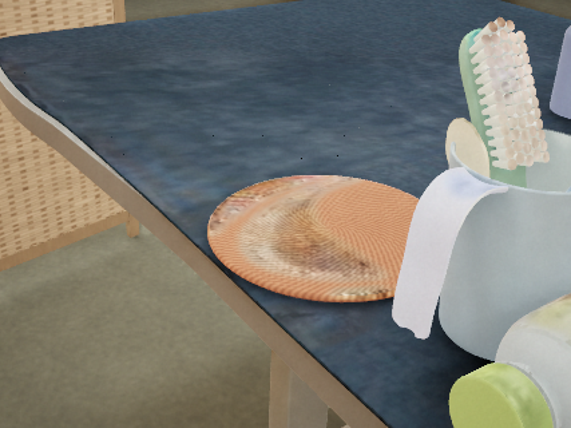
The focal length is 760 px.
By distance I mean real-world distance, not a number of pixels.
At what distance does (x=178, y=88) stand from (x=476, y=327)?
1.469 feet

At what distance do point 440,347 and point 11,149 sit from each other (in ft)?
4.471

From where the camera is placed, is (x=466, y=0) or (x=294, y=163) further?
(x=466, y=0)

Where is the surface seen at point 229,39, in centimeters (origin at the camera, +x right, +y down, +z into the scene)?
(-6.7, -20.7, 90.0)

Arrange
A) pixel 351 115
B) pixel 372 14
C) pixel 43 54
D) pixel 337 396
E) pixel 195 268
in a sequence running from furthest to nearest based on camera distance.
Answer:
1. pixel 372 14
2. pixel 43 54
3. pixel 351 115
4. pixel 195 268
5. pixel 337 396

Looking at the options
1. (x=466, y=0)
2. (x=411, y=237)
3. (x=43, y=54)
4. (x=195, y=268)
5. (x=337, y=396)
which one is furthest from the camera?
(x=466, y=0)

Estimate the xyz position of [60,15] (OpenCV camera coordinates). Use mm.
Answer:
(-460, -407, 1553)

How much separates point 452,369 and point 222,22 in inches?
27.08

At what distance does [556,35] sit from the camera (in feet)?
3.177

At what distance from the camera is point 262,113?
0.692 metres

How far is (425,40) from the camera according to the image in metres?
0.925

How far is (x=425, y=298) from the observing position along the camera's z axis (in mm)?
345

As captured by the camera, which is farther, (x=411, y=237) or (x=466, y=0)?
(x=466, y=0)

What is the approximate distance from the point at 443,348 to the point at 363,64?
490 millimetres

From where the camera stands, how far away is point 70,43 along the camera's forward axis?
863mm

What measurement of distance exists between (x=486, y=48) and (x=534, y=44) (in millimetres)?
602

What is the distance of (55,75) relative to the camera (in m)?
0.763

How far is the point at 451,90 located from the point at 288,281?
0.401 metres

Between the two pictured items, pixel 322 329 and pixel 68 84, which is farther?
pixel 68 84

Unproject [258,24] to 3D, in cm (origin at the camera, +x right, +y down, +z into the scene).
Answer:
(-3.4, -24.0, 96.4)

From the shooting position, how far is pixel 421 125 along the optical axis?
68.0 centimetres

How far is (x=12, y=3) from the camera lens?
1.469m

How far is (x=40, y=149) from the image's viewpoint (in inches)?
64.20
